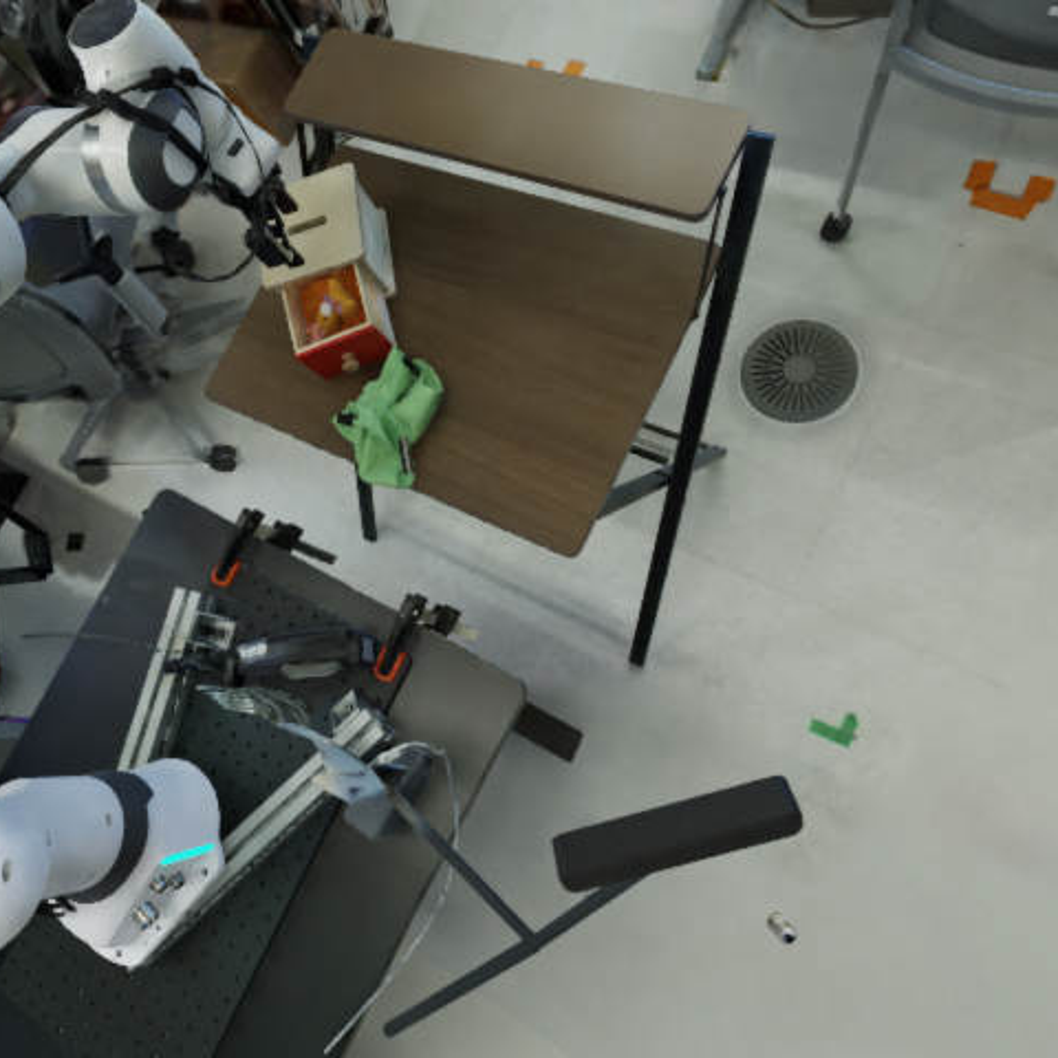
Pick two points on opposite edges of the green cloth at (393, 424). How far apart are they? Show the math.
Actual size ≈ 16.4 cm
Edge pixels: (359, 467), (436, 374)
Apparent size = √((436 − 359)² + (467 − 374)²) = 121 px
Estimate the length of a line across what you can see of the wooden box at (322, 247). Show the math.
Actual size ≈ 26.8 cm
Edge pixels: (300, 178), (362, 365)
Apparent size = √((362 − 300)² + (365 − 178)²) = 197 px
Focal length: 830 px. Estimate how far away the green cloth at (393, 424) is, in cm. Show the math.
Depth = focal length × actual size ÷ apparent size = 830 × 16.4 ÷ 121 = 112.5 cm
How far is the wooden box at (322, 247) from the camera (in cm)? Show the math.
Depth = focal length × actual size ÷ apparent size = 830 × 26.8 ÷ 197 = 112.9 cm
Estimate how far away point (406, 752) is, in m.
0.870
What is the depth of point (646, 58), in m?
2.009
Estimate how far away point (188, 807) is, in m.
0.912
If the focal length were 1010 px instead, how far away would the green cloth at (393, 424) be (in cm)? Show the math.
Depth = focal length × actual size ÷ apparent size = 1010 × 16.4 ÷ 121 = 136.9 cm
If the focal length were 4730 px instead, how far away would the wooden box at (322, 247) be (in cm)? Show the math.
Depth = focal length × actual size ÷ apparent size = 4730 × 26.8 ÷ 197 = 643.5 cm
